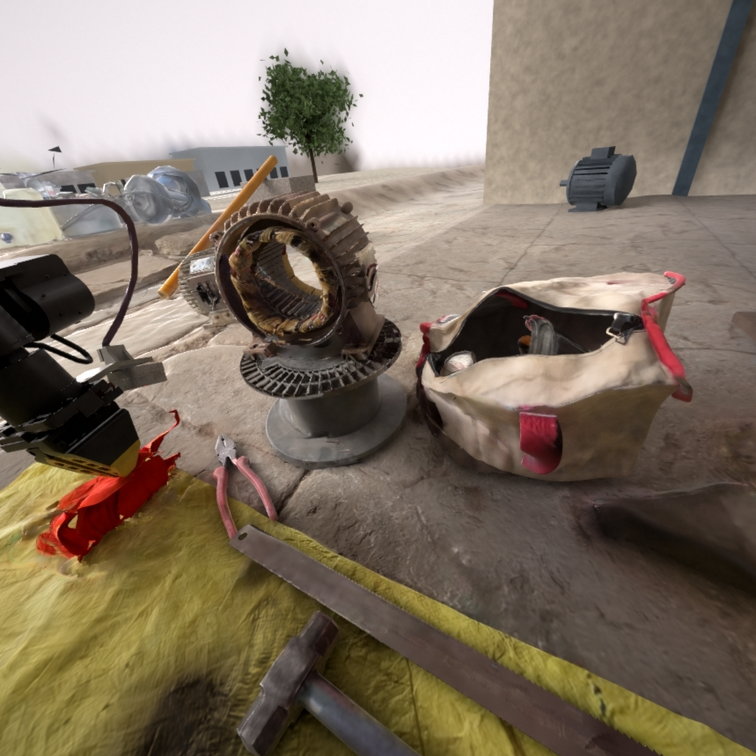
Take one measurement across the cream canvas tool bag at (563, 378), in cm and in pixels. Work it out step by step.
True span ≈ 29.7 cm
Endpoints: (416, 389), (684, 370)
Span in pixels = sqrt((684 - 416)^2 + (389 - 370)^2) = 269 px
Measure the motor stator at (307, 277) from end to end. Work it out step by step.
True span ≈ 20.6 cm
Endpoints: (217, 285), (376, 271)
Span in pixels = sqrt((376 - 217)^2 + (285 - 271)^2) = 160 px
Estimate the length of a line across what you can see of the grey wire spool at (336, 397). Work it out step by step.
True span ≈ 23.9 cm
Endpoints: (267, 415), (397, 382)
Span in pixels = sqrt((397 - 267)^2 + (415 - 382)^2) = 134 px
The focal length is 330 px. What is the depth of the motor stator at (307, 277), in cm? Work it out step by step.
Depth = focal length * true span / span in pixels = 330 * 20.6 / 160 = 42.5 cm
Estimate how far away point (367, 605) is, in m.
0.31
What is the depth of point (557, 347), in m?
0.36
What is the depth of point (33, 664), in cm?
28.9
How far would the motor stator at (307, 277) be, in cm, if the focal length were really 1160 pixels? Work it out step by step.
Depth = focal length * true span / span in pixels = 1160 * 20.6 / 160 = 149.3 cm
